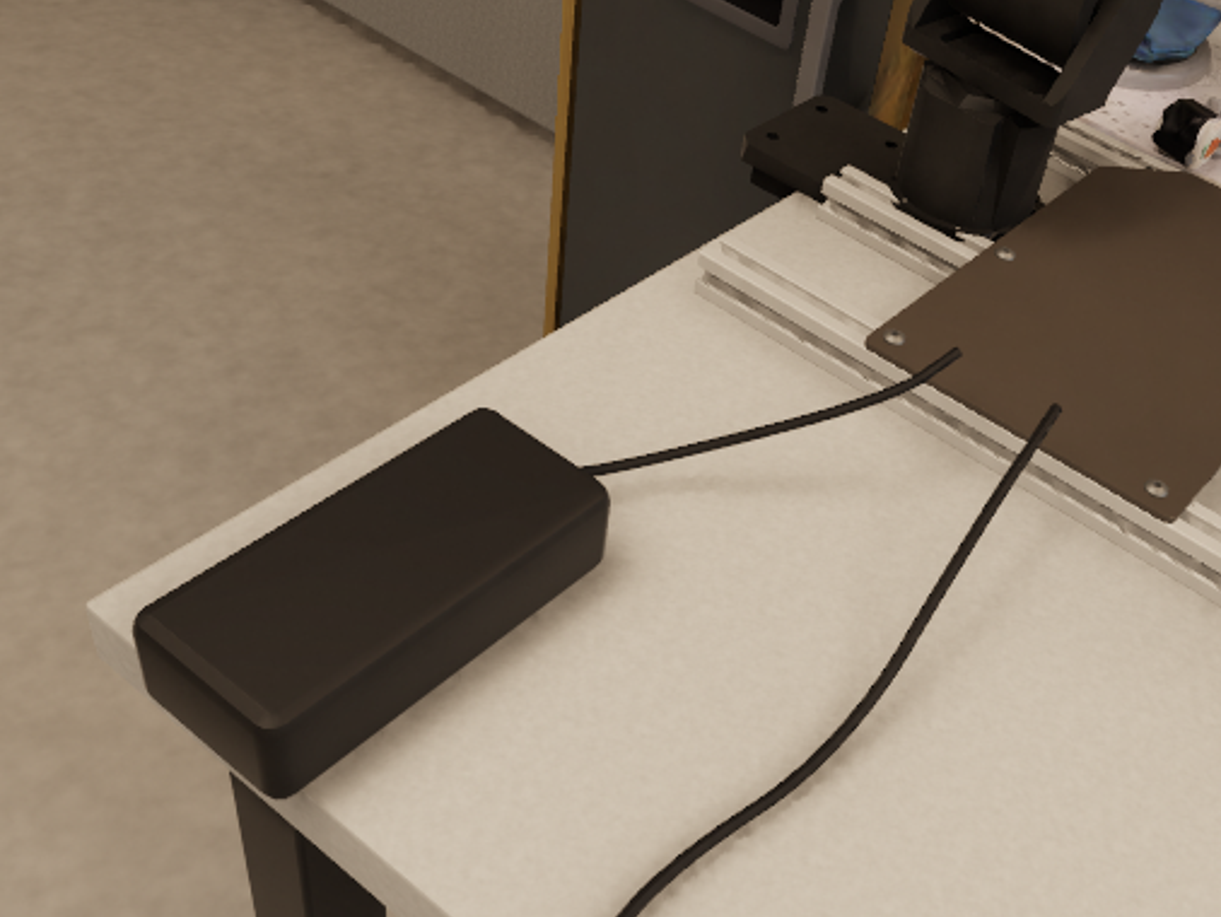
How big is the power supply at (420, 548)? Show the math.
Real size ≈ 13.0 cm
Edges: (185, 726), (552, 449)
Apparent size = √((552 − 185)² + (726 − 449)²) = 460 px
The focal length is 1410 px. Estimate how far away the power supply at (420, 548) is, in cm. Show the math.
Depth = focal length × real size ÷ apparent size = 1410 × 13.0 ÷ 460 = 39.8 cm
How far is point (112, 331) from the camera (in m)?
1.457
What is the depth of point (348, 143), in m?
1.782
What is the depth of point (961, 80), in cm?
57.7
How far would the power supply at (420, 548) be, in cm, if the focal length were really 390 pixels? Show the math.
Depth = focal length × real size ÷ apparent size = 390 × 13.0 ÷ 460 = 11.0 cm
